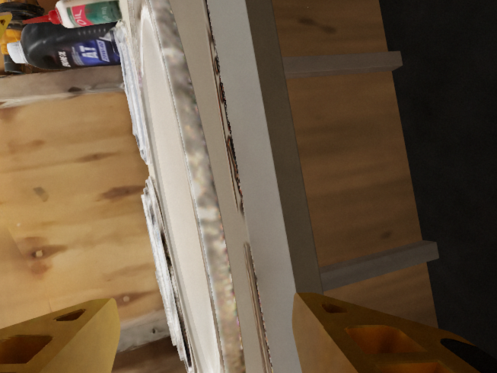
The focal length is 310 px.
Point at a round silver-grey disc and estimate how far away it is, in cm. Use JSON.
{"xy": [126, 79], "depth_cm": 70.0}
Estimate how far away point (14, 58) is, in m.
0.62
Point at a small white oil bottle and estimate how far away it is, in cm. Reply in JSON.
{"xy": [110, 7], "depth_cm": 53.7}
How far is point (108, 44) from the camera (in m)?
0.64
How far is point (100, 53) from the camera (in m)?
0.66
